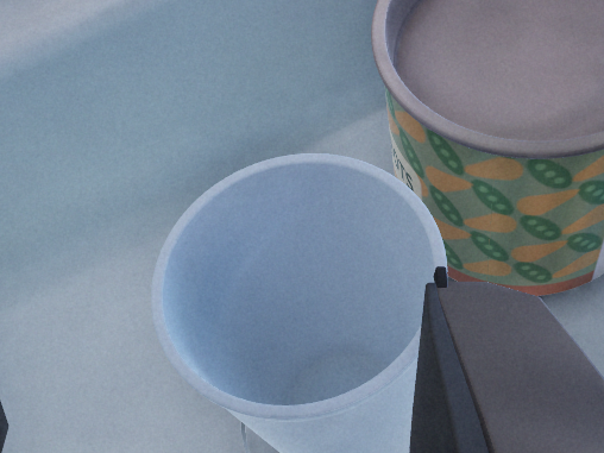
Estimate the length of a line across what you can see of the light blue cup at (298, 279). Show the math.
Real size ≈ 4.9 cm
Opposite edges: (265, 440), (324, 153)
Apparent size = √((324 − 265)² + (440 − 153)²) = 293 px
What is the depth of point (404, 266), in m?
0.146
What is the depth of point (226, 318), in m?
0.154
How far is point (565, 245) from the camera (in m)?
0.172
